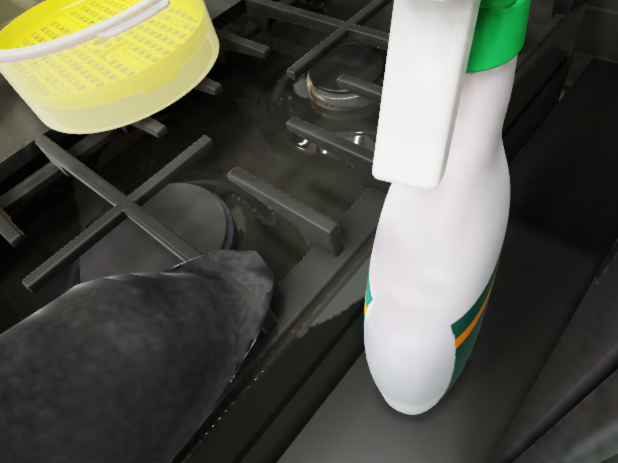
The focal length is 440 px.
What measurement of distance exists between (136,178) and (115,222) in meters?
0.14

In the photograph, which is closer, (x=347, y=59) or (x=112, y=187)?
(x=112, y=187)

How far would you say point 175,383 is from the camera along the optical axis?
0.585ft

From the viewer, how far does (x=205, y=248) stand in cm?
29.7

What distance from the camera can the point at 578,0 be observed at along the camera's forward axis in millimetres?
373

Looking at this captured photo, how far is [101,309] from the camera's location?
172 millimetres

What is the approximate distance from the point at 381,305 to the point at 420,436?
0.13m

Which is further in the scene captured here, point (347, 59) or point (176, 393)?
point (347, 59)

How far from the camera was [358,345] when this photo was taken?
32.8 centimetres

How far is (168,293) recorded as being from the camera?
0.637ft

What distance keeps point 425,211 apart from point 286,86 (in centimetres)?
30.9

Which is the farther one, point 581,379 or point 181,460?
point 181,460

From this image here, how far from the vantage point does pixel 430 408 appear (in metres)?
0.27

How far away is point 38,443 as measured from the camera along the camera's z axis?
15.0 centimetres

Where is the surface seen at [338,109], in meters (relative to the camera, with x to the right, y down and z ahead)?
(0.026, -0.108, 0.391)

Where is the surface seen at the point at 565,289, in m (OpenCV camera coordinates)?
(0.180, 0.041, 0.307)

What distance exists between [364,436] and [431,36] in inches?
9.68
